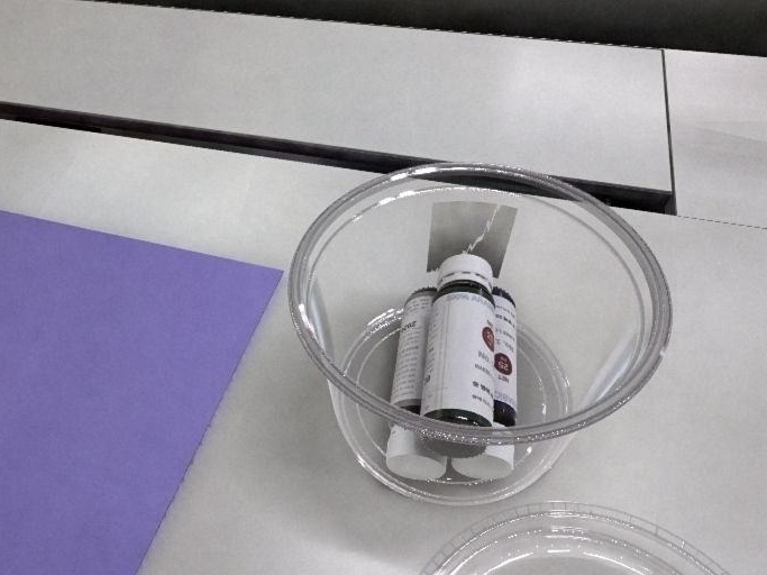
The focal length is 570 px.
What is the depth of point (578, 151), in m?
0.33
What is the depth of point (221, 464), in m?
0.23
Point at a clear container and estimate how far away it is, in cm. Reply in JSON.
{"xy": [599, 286], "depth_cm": 20.6}
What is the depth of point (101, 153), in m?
0.36
